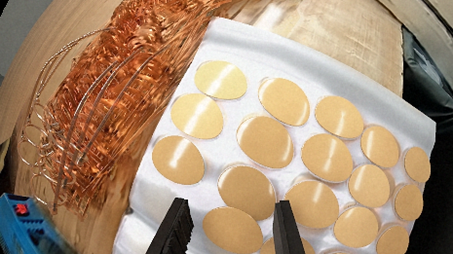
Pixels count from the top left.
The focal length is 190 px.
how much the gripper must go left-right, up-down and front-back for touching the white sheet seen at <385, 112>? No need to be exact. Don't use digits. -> six inches right, then three inches up, then two inches forward
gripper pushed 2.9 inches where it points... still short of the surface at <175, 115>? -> no
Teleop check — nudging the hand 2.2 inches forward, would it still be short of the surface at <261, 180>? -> no
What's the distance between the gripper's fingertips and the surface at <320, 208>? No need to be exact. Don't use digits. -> three inches
